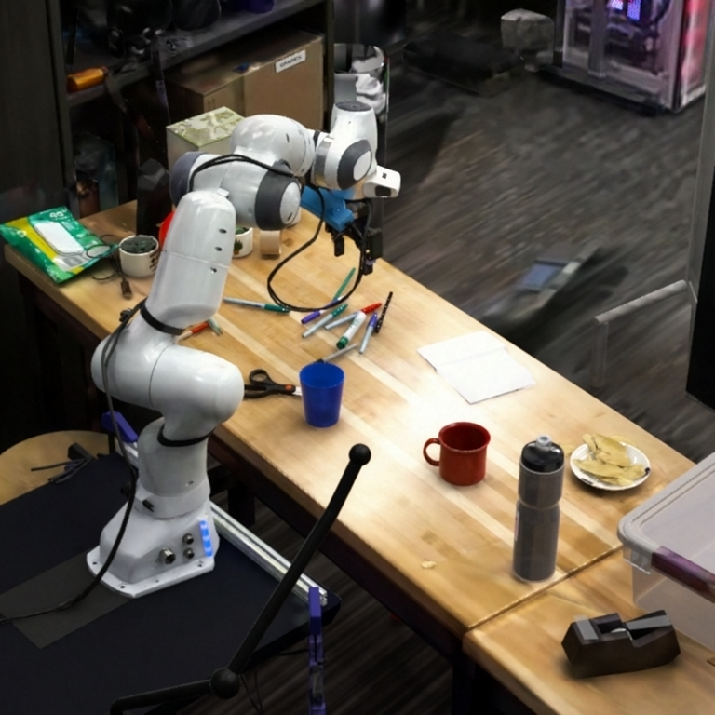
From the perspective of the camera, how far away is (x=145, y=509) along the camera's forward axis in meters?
2.972

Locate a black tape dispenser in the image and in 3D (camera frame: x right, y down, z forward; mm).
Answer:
(586,650), at (342, 436, 2726)

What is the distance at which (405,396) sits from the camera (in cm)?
337.7

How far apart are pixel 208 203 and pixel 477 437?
2.171 feet

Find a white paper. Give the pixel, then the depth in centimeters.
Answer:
(460, 357), 347.7 centimeters

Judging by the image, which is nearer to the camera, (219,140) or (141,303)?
(141,303)

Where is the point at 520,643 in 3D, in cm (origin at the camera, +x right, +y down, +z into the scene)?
(25.2, 44.2, 282.2)

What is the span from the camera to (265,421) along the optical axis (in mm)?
3308

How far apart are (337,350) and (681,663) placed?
1.012 meters

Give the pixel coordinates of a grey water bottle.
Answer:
(540,519)

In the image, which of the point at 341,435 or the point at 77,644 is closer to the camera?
the point at 77,644

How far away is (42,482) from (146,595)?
0.774 m

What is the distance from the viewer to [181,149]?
12.909 ft

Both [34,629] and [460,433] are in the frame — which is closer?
[34,629]

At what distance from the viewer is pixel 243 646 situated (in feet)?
8.194

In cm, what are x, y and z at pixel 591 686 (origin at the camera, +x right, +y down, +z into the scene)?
(35.1, 49.4, 274.4)

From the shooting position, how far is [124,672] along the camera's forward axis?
9.260 feet

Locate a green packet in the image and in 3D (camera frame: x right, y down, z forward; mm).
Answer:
(60, 252), at (-606, -214, 3738)

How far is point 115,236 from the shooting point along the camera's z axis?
3.863 meters

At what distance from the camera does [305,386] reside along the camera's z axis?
324.1 cm

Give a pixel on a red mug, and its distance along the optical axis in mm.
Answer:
(461, 465), 3118 mm

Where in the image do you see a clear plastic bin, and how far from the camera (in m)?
[681, 584], 2.735 m

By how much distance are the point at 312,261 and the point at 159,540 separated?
3.212 ft
